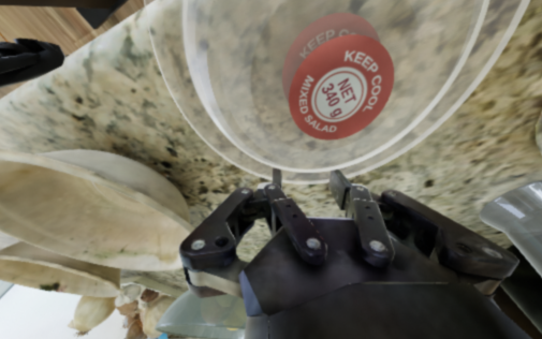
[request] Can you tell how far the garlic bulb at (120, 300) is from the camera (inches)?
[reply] The garlic bulb at (120, 300) sits about 16 in away.
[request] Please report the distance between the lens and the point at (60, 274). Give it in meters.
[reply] About 0.35 m from the camera.
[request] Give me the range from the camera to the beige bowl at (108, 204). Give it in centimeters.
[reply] Maybe 24 cm.
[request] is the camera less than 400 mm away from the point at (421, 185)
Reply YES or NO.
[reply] YES.
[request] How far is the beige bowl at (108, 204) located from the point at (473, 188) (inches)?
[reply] It comes to 18 in.
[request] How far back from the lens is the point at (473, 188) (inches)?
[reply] It's about 7 in away.
